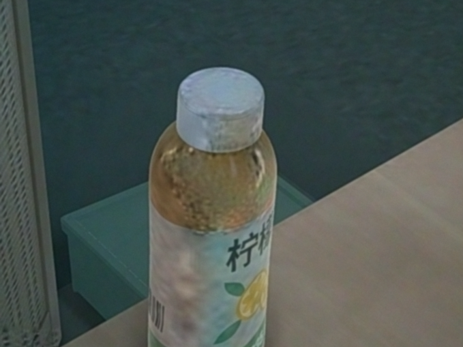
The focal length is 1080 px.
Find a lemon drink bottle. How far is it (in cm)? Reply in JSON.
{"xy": [208, 279], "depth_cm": 51.7}
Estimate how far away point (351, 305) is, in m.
0.63
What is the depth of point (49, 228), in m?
1.43
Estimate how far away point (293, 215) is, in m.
0.69
